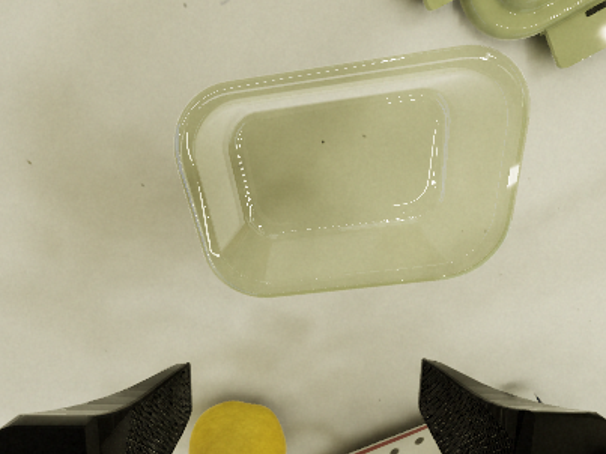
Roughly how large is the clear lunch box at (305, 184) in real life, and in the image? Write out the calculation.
Actual size ≈ 13.7 cm
Opposite edges: (187, 202), (524, 151)
Size in pixels = √((524 − 187)² + (202 − 151)²) = 341 px
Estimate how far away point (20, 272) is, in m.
0.227
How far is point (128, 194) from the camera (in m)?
0.200
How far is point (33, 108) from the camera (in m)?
0.178
